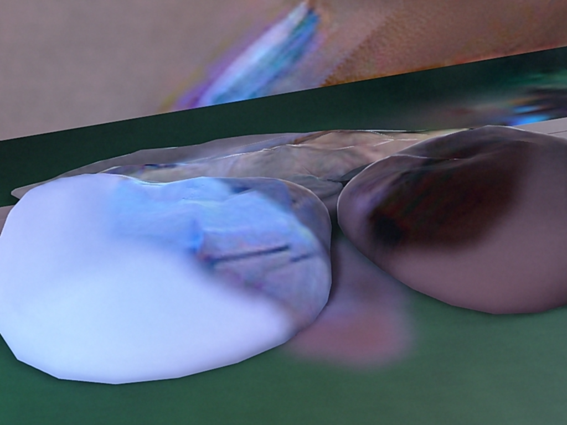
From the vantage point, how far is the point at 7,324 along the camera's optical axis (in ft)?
1.41

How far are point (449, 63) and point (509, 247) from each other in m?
0.17

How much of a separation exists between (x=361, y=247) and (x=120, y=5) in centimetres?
23.2

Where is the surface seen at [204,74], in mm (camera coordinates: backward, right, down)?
(-516, -57, -99)

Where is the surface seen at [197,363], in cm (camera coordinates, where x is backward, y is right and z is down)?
(-38.4, -4.6, 8.1)

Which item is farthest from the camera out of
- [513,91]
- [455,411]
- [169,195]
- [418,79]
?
[418,79]

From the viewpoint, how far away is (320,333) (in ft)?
1.29

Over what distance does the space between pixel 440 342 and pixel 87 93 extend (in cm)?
31.1

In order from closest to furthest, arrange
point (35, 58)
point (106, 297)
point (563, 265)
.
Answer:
point (563, 265)
point (106, 297)
point (35, 58)

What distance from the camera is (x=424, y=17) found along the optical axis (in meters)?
0.50

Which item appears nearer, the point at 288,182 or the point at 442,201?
the point at 442,201

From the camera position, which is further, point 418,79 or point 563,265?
point 418,79

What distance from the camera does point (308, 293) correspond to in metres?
0.41

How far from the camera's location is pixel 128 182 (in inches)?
19.27

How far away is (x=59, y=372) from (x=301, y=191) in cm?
18.8

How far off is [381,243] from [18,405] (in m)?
0.22

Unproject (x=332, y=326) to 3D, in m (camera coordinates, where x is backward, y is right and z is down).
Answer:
(-0.398, 0.027, 0.063)

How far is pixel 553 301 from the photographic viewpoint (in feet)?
1.24

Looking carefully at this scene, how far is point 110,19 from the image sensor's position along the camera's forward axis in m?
0.49

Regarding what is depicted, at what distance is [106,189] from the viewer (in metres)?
0.49

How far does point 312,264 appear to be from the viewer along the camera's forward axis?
0.42 meters

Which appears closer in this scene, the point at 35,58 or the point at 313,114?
the point at 35,58

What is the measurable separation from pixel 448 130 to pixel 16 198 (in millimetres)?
360
